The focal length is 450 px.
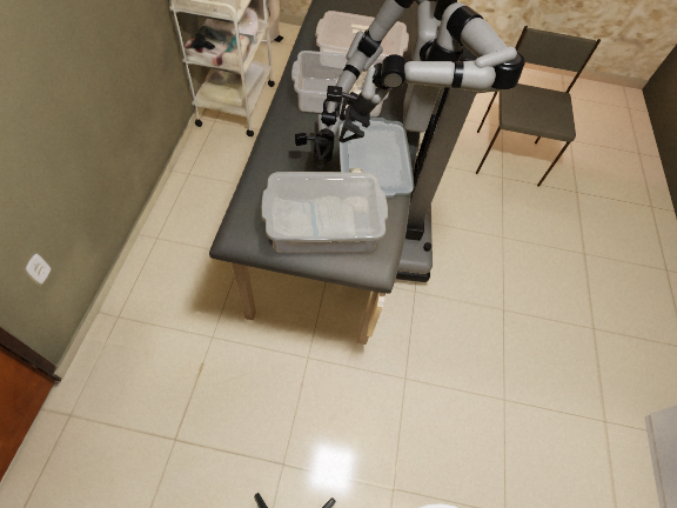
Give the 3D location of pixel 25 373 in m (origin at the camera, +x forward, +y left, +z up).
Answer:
(1.801, 1.264, -0.482)

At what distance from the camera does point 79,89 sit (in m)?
1.760

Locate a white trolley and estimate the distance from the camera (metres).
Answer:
(243,68), 2.490 metres

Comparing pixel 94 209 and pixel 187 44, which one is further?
pixel 187 44

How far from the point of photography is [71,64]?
5.530 ft

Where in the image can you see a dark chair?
(528,105)

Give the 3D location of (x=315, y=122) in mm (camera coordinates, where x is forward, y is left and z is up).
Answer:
(1864, 95, 545)

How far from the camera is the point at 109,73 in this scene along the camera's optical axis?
193.1cm

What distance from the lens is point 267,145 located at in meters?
1.776

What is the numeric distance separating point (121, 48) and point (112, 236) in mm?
872

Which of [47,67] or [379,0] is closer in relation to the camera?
[47,67]

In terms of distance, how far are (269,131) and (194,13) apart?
37.46 inches

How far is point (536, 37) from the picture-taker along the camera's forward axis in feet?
8.112

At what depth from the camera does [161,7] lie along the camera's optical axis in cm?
223.8

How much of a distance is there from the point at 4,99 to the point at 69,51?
0.366 m

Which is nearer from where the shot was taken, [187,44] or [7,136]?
[7,136]

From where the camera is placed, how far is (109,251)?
7.283 feet

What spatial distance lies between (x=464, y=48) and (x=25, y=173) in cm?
157.9

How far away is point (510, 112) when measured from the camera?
2.568 m
